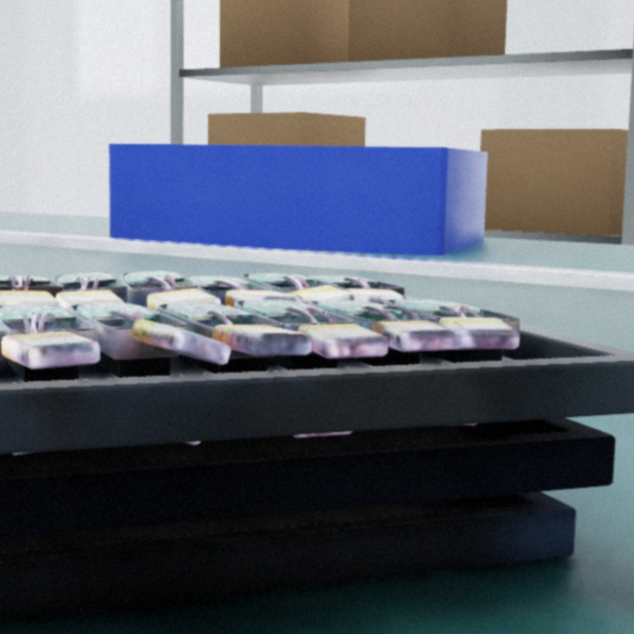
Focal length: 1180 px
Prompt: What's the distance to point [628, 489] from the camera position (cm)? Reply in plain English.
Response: Looks like 35.9 cm.

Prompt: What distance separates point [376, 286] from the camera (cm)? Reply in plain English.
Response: Roughly 37.7 cm.

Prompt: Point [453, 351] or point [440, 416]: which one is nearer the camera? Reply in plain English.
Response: Point [440, 416] is closer.

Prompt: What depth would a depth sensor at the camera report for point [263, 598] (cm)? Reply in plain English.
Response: Roughly 26.1 cm from the viewpoint.

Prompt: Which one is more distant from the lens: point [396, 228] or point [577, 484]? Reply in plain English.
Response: Probably point [396, 228].

